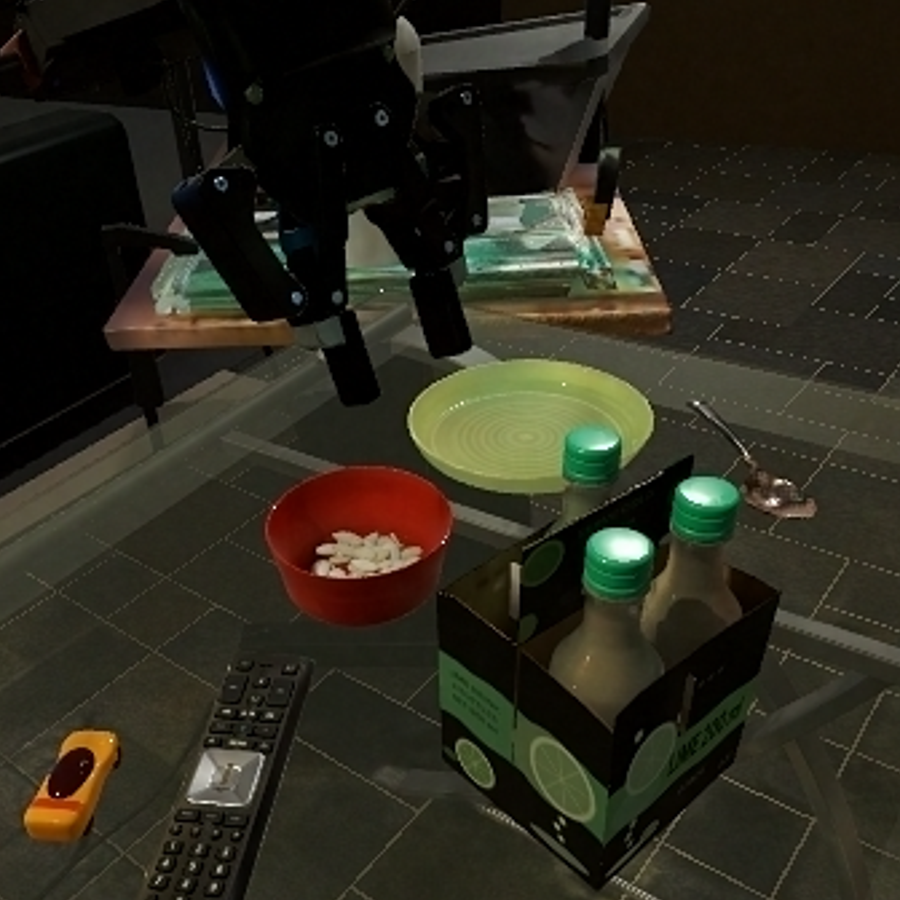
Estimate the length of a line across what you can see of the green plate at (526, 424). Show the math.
Physical span ~ 18.6 cm
Edge pixels: (410, 425), (652, 425)
Span in pixels = 652 - 410 = 242 px
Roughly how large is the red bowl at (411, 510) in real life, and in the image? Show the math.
Physical span ~ 11.7 cm
Edge pixels: (267, 546), (447, 546)
Span in pixels = 447 - 267 = 180 px
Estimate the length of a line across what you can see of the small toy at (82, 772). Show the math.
Physical span ~ 6.6 cm
Edge pixels: (48, 841), (103, 731)
Span in pixels = sqrt((103 - 48)**2 + (841 - 731)**2) = 123 px
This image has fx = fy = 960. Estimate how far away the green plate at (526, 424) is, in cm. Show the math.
Distance = focal length * physical span / span in pixels = 960 * 18.6 / 242 = 73.8 cm
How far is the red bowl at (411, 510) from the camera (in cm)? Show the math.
Distance = focal length * physical span / span in pixels = 960 * 11.7 / 180 = 62.4 cm
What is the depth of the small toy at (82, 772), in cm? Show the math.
Distance = focal length * physical span / span in pixels = 960 * 6.6 / 123 = 51.5 cm
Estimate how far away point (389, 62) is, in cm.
37.7
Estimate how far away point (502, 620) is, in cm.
49.5
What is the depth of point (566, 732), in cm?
41.0
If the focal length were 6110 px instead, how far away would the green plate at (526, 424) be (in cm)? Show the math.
Distance = focal length * physical span / span in pixels = 6110 * 18.6 / 242 = 469.6 cm
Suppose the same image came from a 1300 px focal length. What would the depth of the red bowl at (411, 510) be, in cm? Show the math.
Distance = focal length * physical span / span in pixels = 1300 * 11.7 / 180 = 84.5 cm
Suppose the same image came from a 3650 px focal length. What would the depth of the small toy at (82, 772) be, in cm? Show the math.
Distance = focal length * physical span / span in pixels = 3650 * 6.6 / 123 = 195.9 cm
